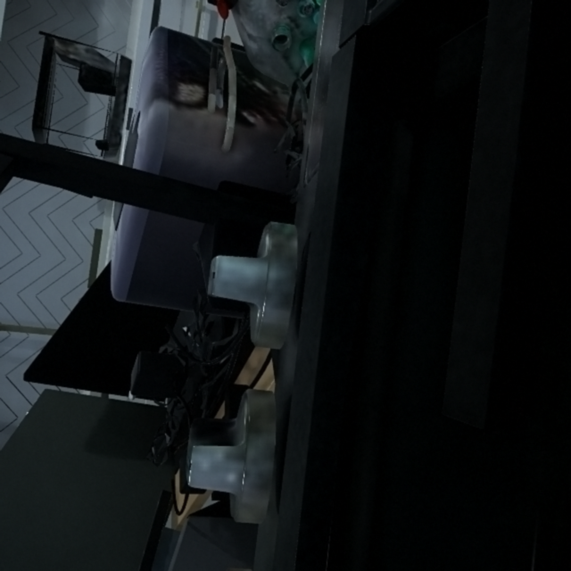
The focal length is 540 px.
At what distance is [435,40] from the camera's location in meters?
0.140

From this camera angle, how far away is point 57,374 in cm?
109.3

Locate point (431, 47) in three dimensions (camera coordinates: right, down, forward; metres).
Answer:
(0.039, -0.063, 0.144)

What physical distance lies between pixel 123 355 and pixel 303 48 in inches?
31.17

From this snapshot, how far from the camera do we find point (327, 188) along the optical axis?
14.1 centimetres

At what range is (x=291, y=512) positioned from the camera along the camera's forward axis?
0.136 meters

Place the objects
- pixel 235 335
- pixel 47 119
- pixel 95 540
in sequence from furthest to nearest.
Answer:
1. pixel 47 119
2. pixel 95 540
3. pixel 235 335

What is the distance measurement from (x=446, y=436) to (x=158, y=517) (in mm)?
1108

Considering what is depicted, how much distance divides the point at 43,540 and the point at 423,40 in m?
1.163

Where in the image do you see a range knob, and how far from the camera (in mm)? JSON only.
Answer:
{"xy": [279, 266], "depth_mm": 204}

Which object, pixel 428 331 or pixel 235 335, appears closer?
pixel 428 331

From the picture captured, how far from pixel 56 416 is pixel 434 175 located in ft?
4.041

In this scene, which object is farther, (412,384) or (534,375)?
(412,384)

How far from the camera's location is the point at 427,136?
14.6 cm

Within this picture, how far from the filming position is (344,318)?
137mm

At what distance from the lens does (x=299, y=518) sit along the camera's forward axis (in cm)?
13.2

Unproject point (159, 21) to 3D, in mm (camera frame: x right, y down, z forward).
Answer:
(-356, -744, 1522)

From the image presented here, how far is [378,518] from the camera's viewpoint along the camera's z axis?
14.2cm
